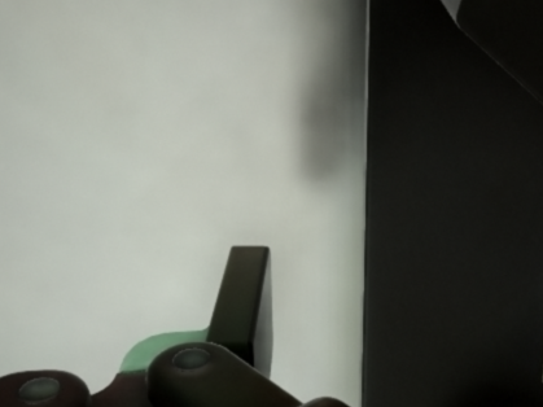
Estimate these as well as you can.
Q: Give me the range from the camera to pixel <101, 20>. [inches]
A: 6.6 inches
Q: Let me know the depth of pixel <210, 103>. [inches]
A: 6.7 inches
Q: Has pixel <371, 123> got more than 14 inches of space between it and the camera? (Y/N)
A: N
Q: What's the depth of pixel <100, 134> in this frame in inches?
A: 6.9 inches
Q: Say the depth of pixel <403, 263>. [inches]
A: 6.5 inches
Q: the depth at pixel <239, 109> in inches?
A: 6.7 inches
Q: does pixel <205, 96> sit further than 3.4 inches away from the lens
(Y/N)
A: Y
